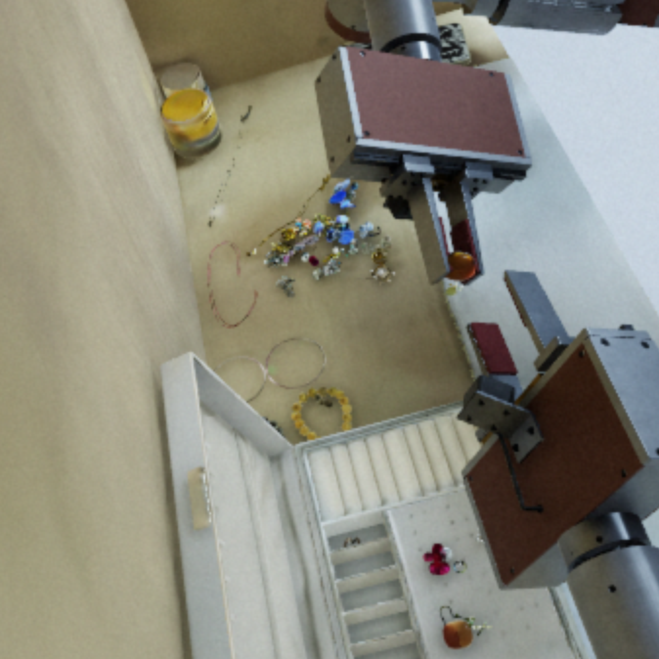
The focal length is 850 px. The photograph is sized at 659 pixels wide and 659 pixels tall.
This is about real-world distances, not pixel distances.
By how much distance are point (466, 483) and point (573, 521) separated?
0.354 feet

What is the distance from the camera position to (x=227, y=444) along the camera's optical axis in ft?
2.131

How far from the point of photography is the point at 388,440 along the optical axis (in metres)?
0.713

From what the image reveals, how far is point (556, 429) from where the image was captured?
47.8 cm

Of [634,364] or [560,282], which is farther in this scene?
[560,282]

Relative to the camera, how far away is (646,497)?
0.449 m

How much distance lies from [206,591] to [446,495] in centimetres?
24.8

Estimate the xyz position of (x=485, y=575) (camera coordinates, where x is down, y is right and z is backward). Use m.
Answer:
(0.183, 0.116, -0.633)

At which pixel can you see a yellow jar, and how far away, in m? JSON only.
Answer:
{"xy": [210, 141], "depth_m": 1.039}

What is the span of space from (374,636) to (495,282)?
37.1 cm

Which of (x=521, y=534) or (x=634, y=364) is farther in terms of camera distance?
(x=521, y=534)

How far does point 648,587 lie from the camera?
0.428 m

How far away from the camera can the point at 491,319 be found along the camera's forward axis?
32.46 inches

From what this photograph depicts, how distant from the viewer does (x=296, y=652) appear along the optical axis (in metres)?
0.597

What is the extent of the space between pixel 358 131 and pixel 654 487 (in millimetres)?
302

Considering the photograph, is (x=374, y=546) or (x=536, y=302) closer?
(x=536, y=302)

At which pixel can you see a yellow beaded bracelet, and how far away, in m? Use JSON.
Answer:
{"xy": [304, 395], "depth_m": 0.810}

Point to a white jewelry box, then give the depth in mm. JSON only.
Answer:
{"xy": [255, 611], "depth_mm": 571}

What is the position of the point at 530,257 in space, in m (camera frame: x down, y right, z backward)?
(-0.072, 0.200, -0.861)

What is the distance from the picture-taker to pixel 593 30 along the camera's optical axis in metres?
0.781
